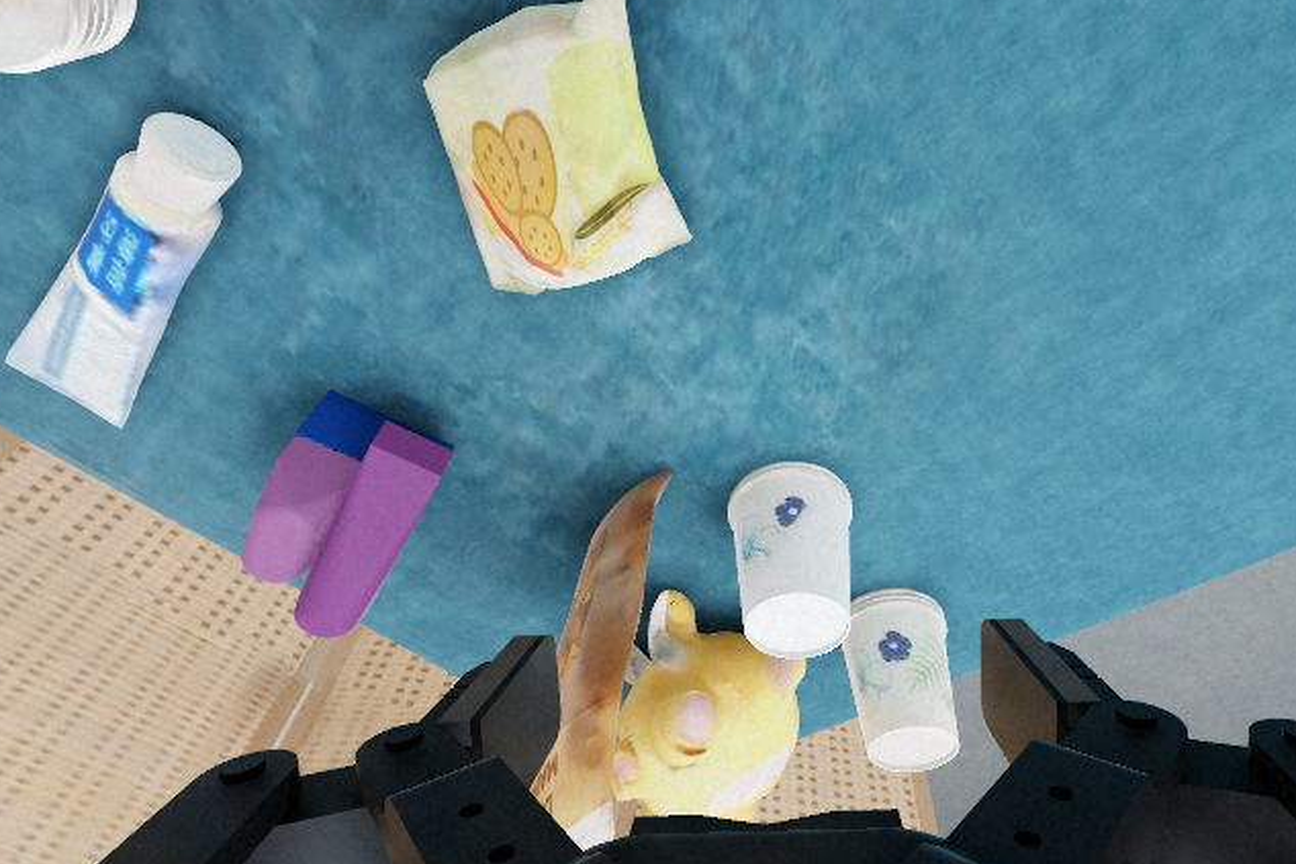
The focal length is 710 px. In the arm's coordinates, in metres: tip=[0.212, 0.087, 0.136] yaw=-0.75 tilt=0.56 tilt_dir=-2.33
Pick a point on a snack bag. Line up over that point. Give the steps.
Snack bag: at (538, 99)
Where the gripper would land: (758, 232)
Offset right in the image ≈ -0.078 m
Offset up in the image ≈ 0.067 m
Image right, in the arm's axes = (cos(yaw), sin(yaw)) = (cos(-0.75), sin(-0.75)) = (0.732, -0.682)
Image up, in the arm's axes = (-sin(yaw), cos(yaw)) = (0.682, 0.732)
Move = offset right * image right + offset up * image up = -0.078 * (0.732, -0.682) + 0.067 * (0.682, 0.732) = (-0.011, 0.102) m
New position = tip + move = (0.212, 0.087) + (-0.011, 0.102) = (0.201, 0.189) m
Distance to move = sqrt((-0.011)^2 + 0.102^2) = 0.103 m
Lined up before moving (within 0.02 m)? 0.103 >= 0.02, so no
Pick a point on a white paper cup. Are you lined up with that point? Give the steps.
White paper cup: at (781, 532)
Where the gripper would land: (758, 232)
Offset right in the image ≈ 0.006 m
Offset up in the image ≈ -0.143 m
Image right, in the arm's axes = (cos(yaw), sin(yaw)) = (cos(-0.75), sin(-0.75)) = (0.732, -0.682)
Image up, in the arm's axes = (-sin(yaw), cos(yaw)) = (0.682, 0.732)
Move = offset right * image right + offset up * image up = 0.006 * (0.732, -0.682) + (-0.143) * (0.682, 0.732) = (-0.093, -0.109) m
New position = tip + move = (0.212, 0.087) + (-0.093, -0.109) = (0.119, -0.022) m
Distance to move = sqrt((-0.093)^2 + (-0.109)^2) = 0.143 m
Lined up (within 0.02 m)? 0.143 >= 0.02, so no
